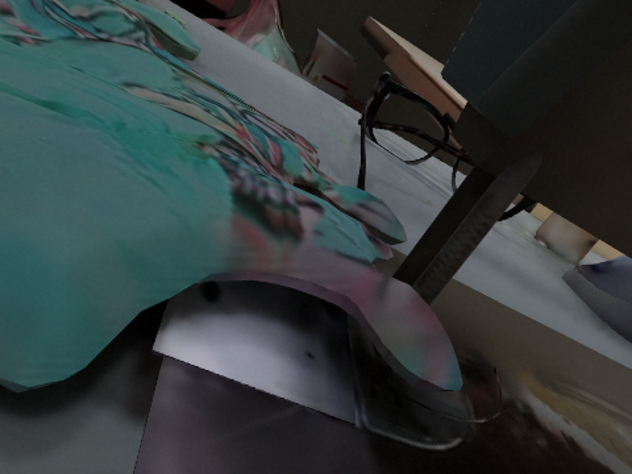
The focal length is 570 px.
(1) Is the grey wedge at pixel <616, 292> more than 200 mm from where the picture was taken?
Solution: Yes
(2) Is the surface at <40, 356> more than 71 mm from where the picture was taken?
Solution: Yes
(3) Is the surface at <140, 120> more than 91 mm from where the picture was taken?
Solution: Yes
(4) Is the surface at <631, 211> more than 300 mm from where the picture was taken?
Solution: No
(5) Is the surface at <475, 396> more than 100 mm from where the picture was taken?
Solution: Yes
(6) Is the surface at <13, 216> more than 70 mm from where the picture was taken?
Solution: Yes
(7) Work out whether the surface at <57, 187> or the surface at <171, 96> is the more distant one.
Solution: The surface at <171, 96> is more distant.
